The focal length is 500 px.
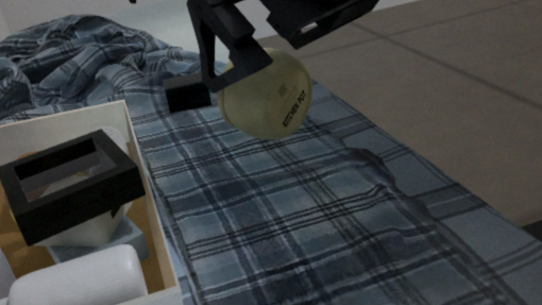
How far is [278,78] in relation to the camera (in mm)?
388

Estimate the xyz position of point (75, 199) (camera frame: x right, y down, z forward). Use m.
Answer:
(-0.106, 0.025, 0.272)

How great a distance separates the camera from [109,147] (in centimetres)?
31.1

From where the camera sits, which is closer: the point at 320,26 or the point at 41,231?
the point at 41,231

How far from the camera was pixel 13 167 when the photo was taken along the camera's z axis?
305mm

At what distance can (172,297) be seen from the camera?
0.755 feet

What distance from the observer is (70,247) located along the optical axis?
0.974 feet

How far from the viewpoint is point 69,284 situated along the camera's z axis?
243mm

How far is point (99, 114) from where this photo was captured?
422mm

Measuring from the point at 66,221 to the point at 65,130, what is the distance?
0.17 metres

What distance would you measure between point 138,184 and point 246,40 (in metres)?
0.11

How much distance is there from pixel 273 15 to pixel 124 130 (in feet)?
0.63

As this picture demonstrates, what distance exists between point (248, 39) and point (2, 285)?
0.20 metres

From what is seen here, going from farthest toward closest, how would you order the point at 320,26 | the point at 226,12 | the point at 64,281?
the point at 320,26, the point at 226,12, the point at 64,281

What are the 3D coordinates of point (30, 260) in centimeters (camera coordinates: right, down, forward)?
(-15.5, 7.0, 31.9)

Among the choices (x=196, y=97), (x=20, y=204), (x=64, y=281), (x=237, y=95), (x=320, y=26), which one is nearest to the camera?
(x=64, y=281)

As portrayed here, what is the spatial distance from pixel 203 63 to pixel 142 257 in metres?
0.15

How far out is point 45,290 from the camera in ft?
0.79

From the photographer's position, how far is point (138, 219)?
1.130 ft

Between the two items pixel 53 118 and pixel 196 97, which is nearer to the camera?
pixel 53 118

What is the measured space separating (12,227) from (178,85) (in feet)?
0.65

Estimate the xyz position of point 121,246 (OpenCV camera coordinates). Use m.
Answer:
(-0.078, 0.049, 0.263)

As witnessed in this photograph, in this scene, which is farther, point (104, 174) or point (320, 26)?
point (320, 26)
